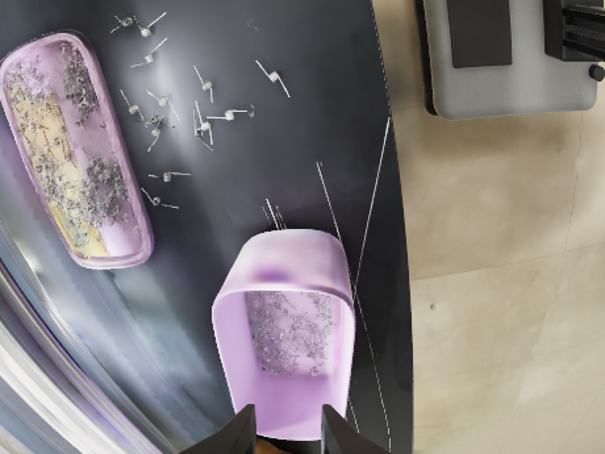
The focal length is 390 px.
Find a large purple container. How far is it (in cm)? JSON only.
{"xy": [279, 374], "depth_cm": 28.7}
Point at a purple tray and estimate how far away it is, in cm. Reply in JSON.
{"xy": [45, 73], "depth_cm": 16.9}
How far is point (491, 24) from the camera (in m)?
0.704
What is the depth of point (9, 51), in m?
0.163
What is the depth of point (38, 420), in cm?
41.1
